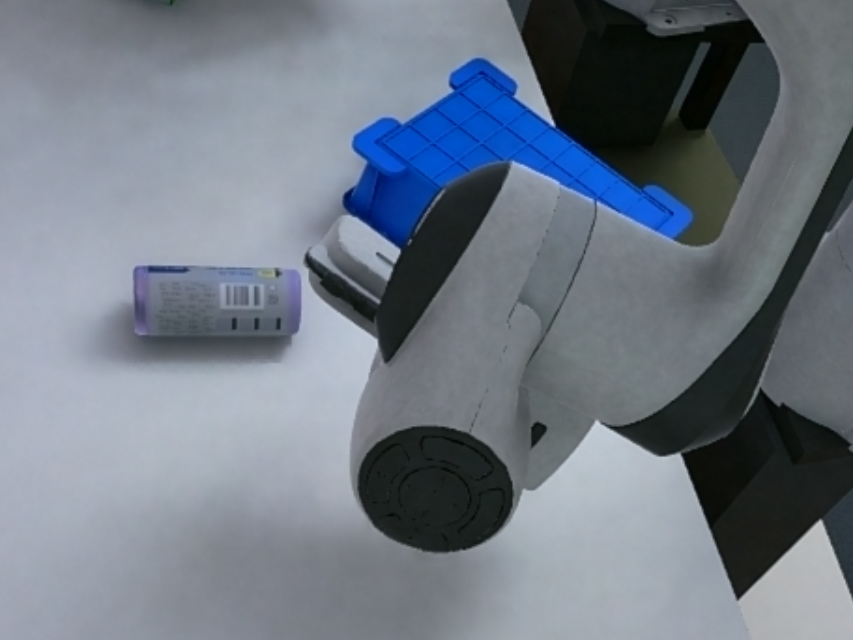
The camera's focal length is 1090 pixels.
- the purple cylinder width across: 4.7 cm.
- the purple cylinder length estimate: 11.0 cm.
